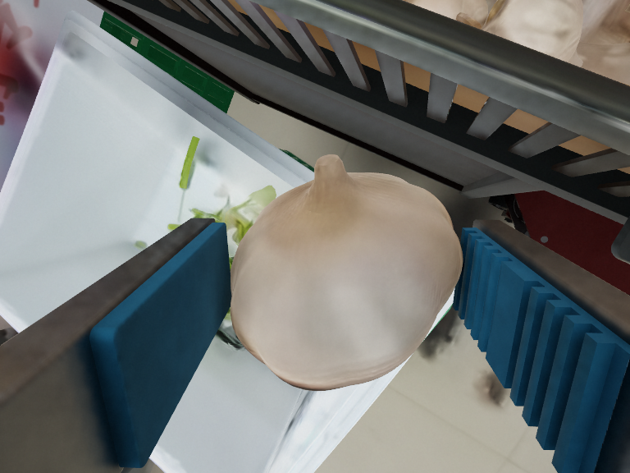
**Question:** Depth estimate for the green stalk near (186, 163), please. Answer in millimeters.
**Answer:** 750 millimetres

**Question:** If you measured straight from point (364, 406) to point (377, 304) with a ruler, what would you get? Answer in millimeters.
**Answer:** 389 millimetres

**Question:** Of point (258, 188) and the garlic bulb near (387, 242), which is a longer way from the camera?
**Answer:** point (258, 188)

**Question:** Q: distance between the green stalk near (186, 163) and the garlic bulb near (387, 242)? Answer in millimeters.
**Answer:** 750 millimetres

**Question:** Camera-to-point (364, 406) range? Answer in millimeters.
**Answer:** 410 millimetres

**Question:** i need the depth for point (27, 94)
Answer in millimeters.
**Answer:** 594 millimetres

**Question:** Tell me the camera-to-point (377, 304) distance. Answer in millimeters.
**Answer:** 68 millimetres

